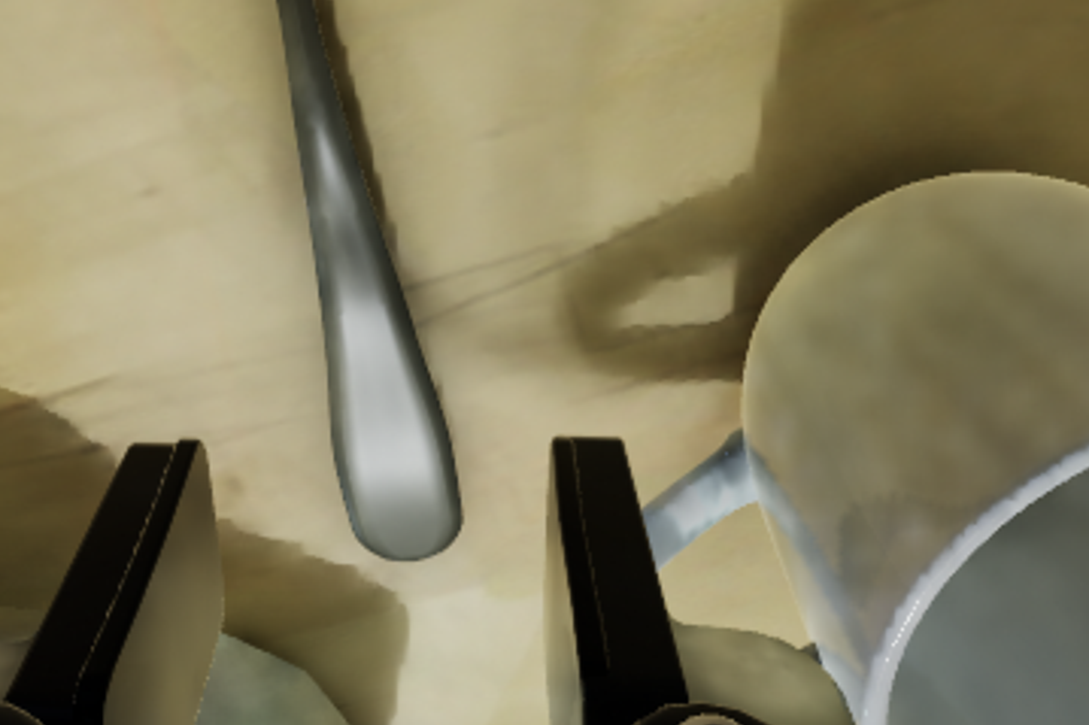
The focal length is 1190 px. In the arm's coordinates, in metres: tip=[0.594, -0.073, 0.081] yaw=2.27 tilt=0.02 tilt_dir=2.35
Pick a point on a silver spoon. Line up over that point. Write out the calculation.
Silver spoon: at (401, 483)
Spot straight below the gripper: (405, 186)
Offset right in the picture ≈ -0.002 m
Offset up in the picture ≈ -0.060 m
Picture right, in the arm's axes = (cos(yaw), sin(yaw)) = (cos(2.27), sin(2.27)) = (-0.644, 0.765)
Picture up, in the arm's axes = (-sin(yaw), cos(yaw)) = (-0.765, -0.644)
Move = offset right × picture right + offset up × picture up = -0.002 × (-0.644, 0.765) + (-0.060) × (-0.765, -0.644) = (0.047, 0.037) m
New position = tip + move = (0.594, -0.073) + (0.047, 0.037) = (0.641, -0.036) m
Distance to move = √(0.047² + 0.037²) = 0.060 m
Lined up to begin with (within 0.02 m)? 0.060 ≥ 0.02, so no
